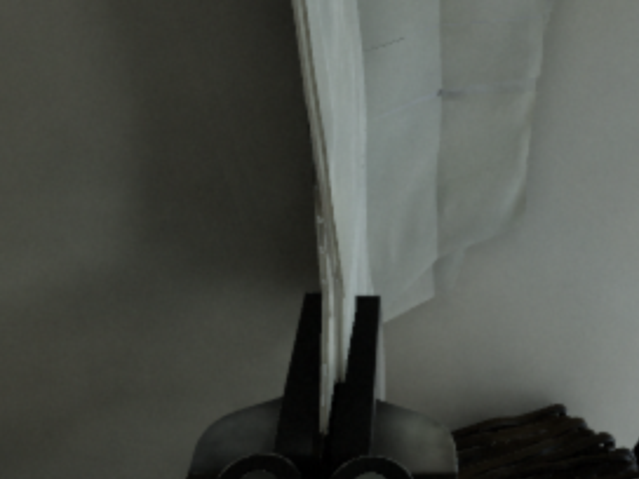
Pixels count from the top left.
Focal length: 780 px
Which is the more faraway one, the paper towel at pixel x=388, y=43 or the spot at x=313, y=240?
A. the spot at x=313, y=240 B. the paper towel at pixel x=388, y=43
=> A
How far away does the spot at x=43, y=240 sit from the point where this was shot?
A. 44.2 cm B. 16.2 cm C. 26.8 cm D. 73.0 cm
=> B
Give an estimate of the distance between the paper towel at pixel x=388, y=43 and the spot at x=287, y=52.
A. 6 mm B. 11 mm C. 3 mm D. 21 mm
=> D
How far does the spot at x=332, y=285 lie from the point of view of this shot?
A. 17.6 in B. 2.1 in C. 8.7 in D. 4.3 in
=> D
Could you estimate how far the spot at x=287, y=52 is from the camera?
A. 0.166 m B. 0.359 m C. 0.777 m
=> A
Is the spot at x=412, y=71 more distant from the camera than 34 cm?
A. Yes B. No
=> B
